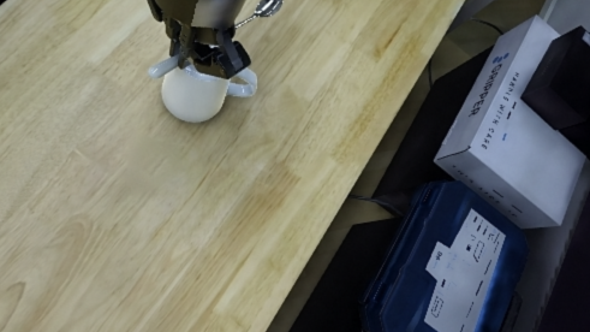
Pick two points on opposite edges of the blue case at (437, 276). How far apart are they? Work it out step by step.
Real size: about 30.8 cm
Edge pixels: (386, 249), (516, 318)
Size in pixels = sqrt((516 - 386)^2 + (318 - 249)^2) = 147 px
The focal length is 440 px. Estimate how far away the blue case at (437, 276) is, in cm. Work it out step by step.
Distance from the camera = focal length * real size / size in pixels = 440 * 30.8 / 147 = 92.2 cm
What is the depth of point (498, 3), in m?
1.79
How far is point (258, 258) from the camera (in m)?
0.57
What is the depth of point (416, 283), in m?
0.87
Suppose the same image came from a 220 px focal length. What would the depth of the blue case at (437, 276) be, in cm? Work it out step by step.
Distance from the camera = focal length * real size / size in pixels = 220 * 30.8 / 147 = 46.1 cm
